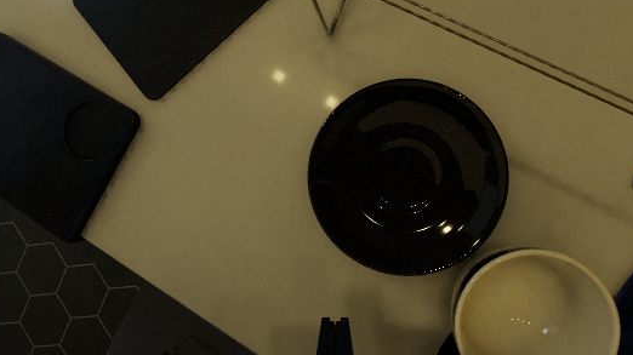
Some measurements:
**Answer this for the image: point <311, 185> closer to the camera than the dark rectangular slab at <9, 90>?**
Yes.

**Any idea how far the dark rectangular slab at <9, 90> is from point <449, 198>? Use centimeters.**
Approx. 44.7 cm.

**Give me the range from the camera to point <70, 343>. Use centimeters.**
Approx. 139.0 cm.

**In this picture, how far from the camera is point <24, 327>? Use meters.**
Approx. 1.428 m.

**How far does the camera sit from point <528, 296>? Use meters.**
Approx. 0.268 m.

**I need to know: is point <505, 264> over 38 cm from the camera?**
No.

